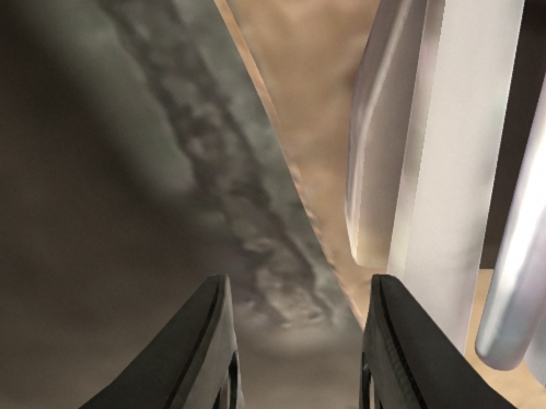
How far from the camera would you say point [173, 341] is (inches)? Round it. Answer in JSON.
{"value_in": 3}
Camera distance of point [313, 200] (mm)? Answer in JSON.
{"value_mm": 171}
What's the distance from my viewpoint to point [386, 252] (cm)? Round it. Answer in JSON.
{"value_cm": 16}
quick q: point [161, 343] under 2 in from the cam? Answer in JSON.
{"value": false}
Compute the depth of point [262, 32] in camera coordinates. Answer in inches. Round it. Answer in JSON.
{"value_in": 6}
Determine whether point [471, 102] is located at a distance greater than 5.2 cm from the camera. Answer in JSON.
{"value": true}
